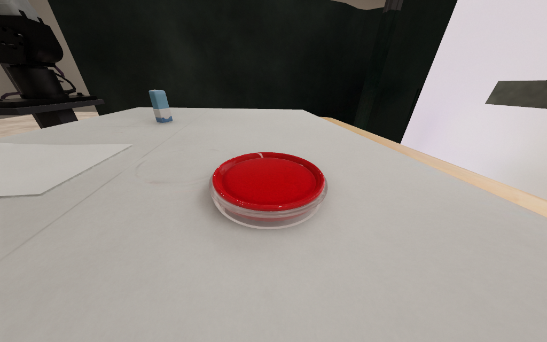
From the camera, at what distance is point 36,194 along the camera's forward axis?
109mm

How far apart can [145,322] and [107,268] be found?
0.032m

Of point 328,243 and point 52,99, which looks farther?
point 52,99

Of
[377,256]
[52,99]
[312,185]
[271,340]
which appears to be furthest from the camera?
[52,99]

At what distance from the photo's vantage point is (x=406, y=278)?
6.9 cm

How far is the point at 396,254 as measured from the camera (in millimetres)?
79

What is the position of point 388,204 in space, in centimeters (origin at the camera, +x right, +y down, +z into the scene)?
(8.0, 2.3, 11.3)

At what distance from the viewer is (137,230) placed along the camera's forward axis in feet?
0.283

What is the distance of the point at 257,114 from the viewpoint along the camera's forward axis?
42.9 centimetres

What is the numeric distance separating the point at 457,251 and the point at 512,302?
0.070ft

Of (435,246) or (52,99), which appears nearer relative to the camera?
(435,246)

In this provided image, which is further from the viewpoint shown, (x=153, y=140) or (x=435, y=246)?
(x=153, y=140)

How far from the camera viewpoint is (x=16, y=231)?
0.273ft

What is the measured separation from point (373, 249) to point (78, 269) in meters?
0.131

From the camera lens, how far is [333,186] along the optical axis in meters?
0.131

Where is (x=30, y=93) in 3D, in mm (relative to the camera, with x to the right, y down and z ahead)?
(-519, -166, 348)

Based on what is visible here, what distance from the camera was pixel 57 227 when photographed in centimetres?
8.6

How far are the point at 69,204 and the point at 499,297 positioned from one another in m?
0.221

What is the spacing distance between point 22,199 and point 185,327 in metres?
0.147

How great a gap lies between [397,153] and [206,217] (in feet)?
0.751

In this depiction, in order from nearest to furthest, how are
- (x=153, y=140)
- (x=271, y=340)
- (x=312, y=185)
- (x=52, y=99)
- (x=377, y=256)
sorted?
(x=271, y=340), (x=377, y=256), (x=312, y=185), (x=153, y=140), (x=52, y=99)

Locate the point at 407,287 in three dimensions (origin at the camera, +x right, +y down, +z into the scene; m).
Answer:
(0.054, 0.047, 0.066)

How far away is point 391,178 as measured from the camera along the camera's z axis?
0.146 m
